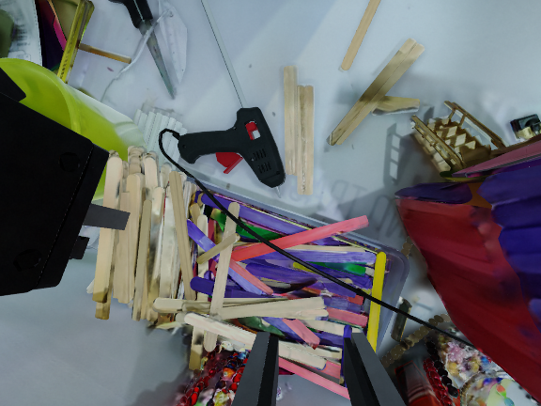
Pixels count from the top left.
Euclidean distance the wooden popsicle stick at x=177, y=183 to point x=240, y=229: 2.6 inches
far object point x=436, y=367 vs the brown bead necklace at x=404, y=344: The brown bead necklace at x=404, y=344
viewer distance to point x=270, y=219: 8.0 inches
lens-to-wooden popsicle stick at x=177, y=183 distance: 7.8 inches
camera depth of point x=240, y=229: 8.1 inches
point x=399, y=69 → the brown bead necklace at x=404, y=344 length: 12.1 inches
